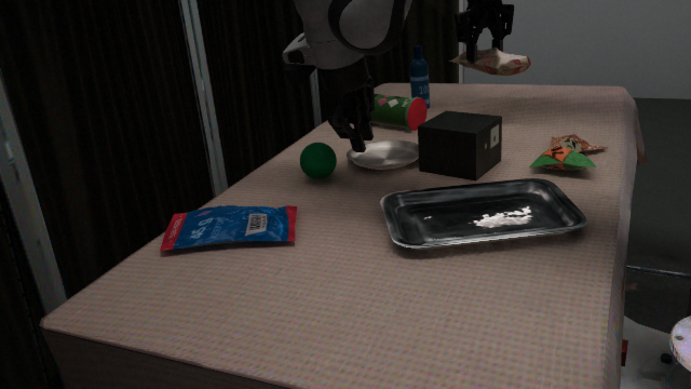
How much distance separates the camera from the spot at pixel (149, 45)?
44.9 inches.
The metal tray near (433, 214) nearer to the lens than the green ball near (315, 168)? Return a boolean.
True
What's the distance to the crumpled wrapper near (502, 65) from the camera position?
48.3 inches.
Guess how far the spot at pixel (450, 68) is from the lens.
69.3 inches.
camera to the metal plate near (383, 160) distance pls
45.6 inches.
